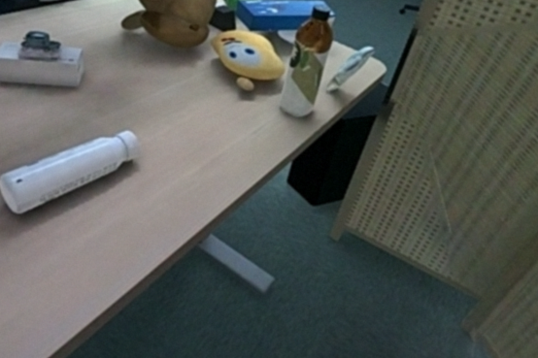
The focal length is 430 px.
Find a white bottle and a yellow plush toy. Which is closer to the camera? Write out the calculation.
White bottle: pixel (17, 195), depth ≈ 48.5 cm
Yellow plush toy: pixel (255, 49), depth ≈ 84.1 cm
Compare the depths: 48.5 < 84.1
Answer: white bottle
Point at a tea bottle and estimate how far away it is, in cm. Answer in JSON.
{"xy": [317, 37], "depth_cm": 70.5}
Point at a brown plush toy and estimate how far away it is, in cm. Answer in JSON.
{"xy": [176, 2], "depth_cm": 85.2}
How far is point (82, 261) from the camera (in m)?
0.48
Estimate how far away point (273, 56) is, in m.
0.85
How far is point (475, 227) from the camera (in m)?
1.20
